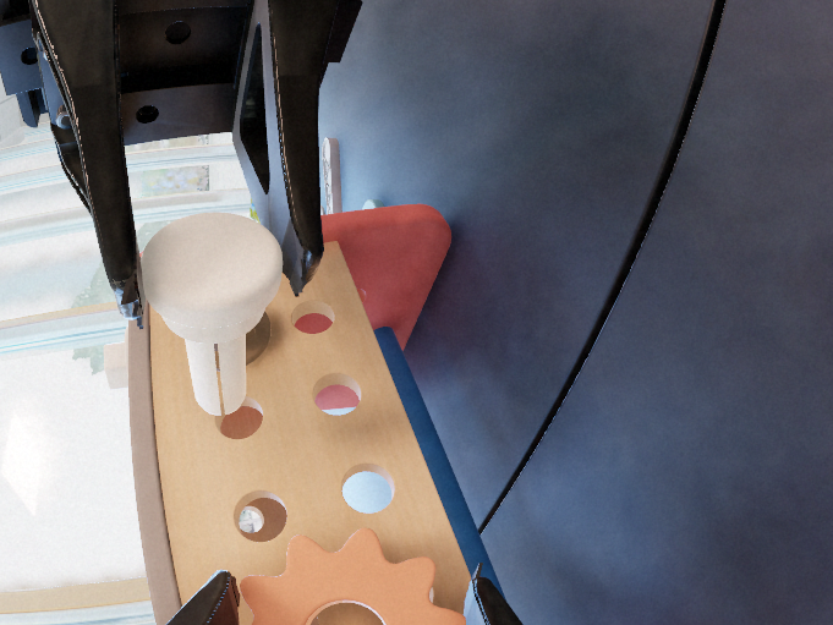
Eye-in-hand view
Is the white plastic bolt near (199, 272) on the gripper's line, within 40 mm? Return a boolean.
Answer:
False
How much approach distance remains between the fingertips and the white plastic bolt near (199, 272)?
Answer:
Approx. 9 mm
